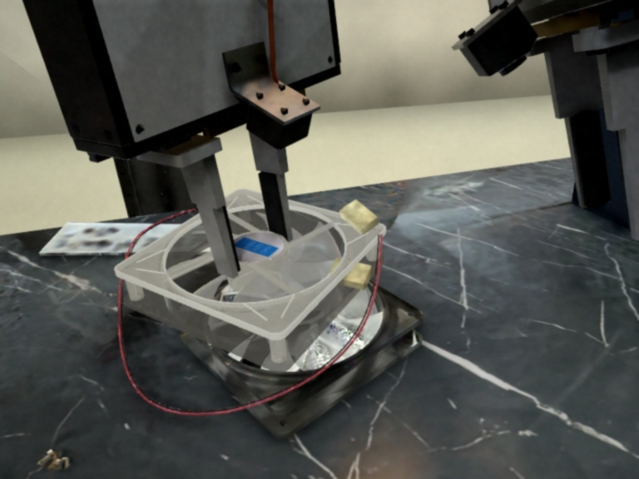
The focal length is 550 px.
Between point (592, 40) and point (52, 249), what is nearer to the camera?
point (592, 40)

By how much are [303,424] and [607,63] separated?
0.754 feet

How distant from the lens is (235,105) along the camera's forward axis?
27.3 cm

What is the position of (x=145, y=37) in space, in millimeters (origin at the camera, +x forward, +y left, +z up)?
(228, 72, 83)

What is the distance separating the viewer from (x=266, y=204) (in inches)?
13.42

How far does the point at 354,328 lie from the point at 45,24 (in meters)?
0.233

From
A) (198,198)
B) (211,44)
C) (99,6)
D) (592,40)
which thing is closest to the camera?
(592,40)

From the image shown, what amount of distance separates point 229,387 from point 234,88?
17.8cm

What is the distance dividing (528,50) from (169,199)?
82.1 cm

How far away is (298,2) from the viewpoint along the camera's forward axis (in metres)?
0.292

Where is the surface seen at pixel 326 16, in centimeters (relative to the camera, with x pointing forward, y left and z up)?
(31.1, -0.4, 12.6)

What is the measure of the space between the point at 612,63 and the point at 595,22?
21 mm

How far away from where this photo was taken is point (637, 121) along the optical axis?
205 millimetres

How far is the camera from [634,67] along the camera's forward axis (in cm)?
19.9

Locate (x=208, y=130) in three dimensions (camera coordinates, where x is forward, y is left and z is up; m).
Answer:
(0.268, 0.054, 0.053)

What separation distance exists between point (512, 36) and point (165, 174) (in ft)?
2.625

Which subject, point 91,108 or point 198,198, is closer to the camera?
point 91,108

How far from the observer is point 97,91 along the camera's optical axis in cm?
22.3

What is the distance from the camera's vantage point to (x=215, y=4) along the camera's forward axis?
0.826 feet

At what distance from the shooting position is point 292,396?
0.301 m

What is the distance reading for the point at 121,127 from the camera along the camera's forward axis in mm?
228

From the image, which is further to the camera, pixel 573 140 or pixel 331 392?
pixel 331 392

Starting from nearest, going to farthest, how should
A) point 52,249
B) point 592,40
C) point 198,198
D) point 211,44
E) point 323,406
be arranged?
point 592,40
point 211,44
point 198,198
point 323,406
point 52,249
